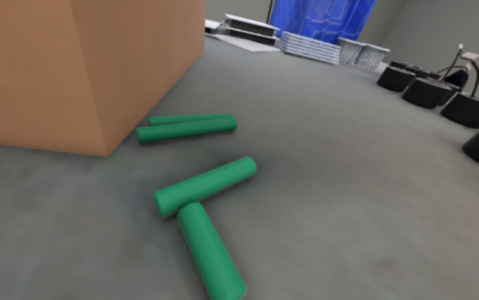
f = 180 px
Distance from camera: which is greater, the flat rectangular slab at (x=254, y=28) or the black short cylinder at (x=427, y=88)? the flat rectangular slab
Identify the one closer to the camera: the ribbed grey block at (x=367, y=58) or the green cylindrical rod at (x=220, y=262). the green cylindrical rod
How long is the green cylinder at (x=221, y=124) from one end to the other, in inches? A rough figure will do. 3 inches
